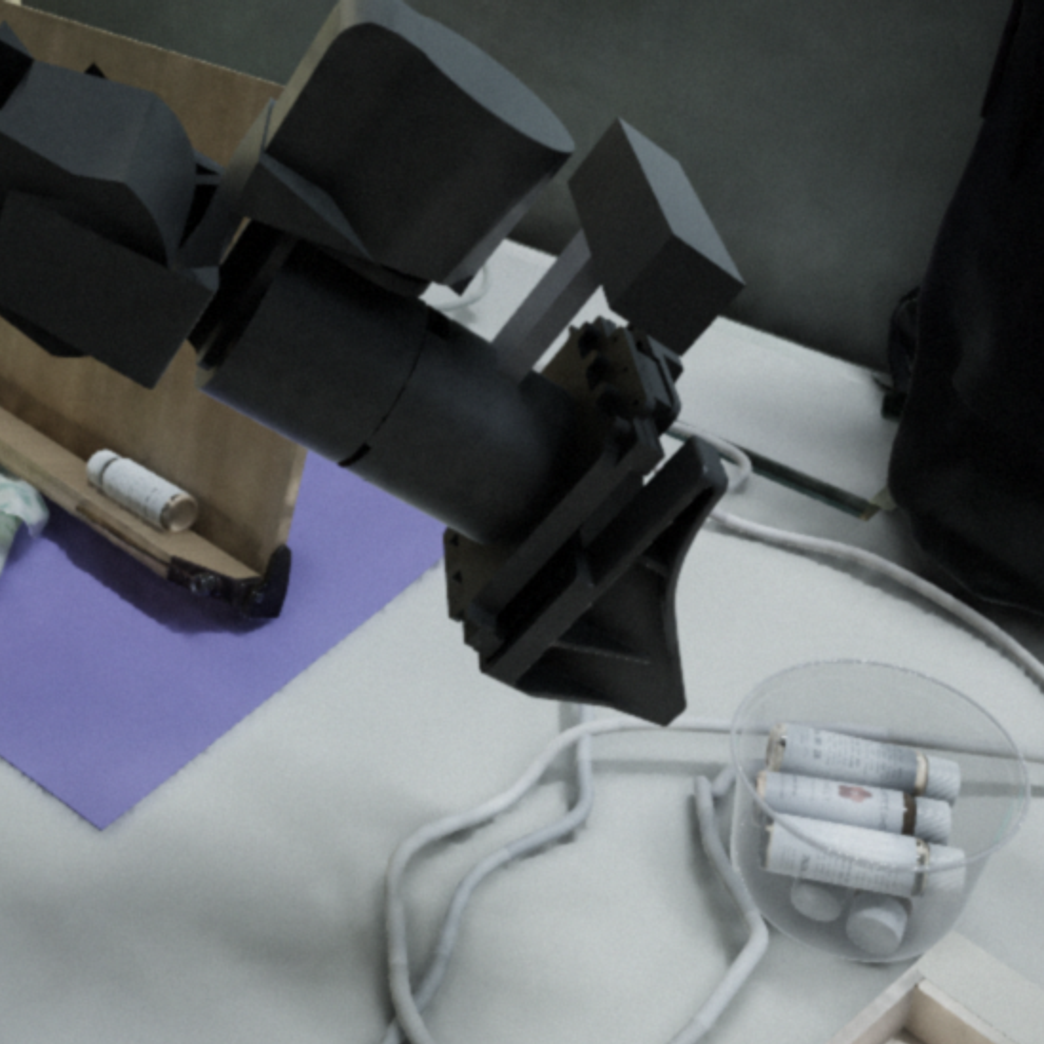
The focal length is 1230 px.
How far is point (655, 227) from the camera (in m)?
0.32
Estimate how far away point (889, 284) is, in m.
0.87
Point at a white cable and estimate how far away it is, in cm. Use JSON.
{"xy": [586, 803], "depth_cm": 55.2}
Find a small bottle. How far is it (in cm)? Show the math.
Position in the image: (911, 773)
Opposite edges: (766, 744), (960, 783)
Apparent size = sqrt((960 - 766)**2 + (783 - 744)**2) = 198 px
Real size ~ 8.0 cm
Depth = focal length * real size / apparent size = 1230 * 8.0 / 198 = 49.7 cm
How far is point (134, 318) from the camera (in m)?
0.32
